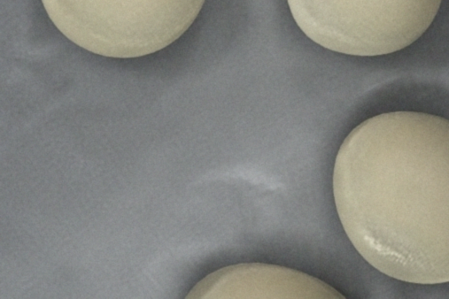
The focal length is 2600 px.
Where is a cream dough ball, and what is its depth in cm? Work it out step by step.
Pixel: (382, 172)
Edges: (404, 280), (425, 113)
Size in the image = √((425 − 404)² + (280 − 113)²) = 168 px
Real size ≈ 6.4 cm
Distance from the camera = focal length × real size / size in the image = 2600 × 6.4 / 168 = 99.0 cm
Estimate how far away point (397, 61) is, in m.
1.011
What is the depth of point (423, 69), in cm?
101.2
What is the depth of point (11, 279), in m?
0.981
